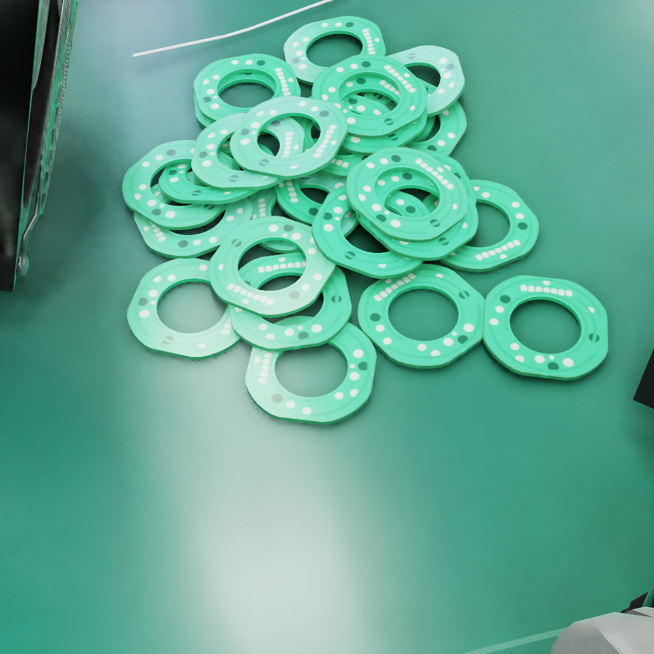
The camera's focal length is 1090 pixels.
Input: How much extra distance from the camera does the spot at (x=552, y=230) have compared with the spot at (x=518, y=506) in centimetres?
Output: 6.6
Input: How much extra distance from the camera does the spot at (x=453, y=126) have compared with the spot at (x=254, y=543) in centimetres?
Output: 10.0
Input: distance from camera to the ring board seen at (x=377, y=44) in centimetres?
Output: 44.1
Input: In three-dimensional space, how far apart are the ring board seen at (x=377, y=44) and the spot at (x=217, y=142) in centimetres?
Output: 8.7
